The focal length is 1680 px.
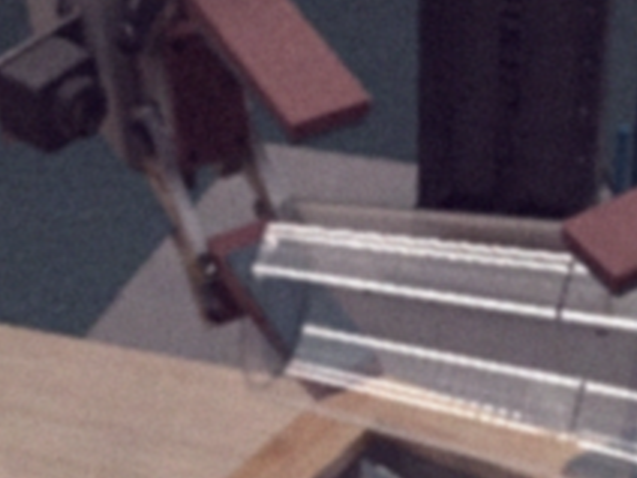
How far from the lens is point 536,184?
1322 millimetres

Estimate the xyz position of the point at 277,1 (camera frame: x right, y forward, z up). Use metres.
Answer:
(-0.010, 0.421, 0.059)

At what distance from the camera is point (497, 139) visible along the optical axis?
50.53 inches

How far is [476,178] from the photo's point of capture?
1339 millimetres

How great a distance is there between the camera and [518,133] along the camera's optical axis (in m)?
1.306

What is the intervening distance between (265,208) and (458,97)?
822 mm

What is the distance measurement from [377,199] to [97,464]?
794 millimetres

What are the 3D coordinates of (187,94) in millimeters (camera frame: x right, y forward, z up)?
(-37, 473, 40)

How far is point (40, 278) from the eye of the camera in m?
2.097

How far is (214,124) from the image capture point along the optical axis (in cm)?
48.2

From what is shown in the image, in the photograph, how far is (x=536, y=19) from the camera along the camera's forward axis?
1.255m

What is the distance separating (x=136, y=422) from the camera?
70.8 centimetres

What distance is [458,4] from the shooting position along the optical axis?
50.04 inches

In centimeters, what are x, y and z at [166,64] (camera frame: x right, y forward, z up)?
(-4.2, 46.6, 4.8)
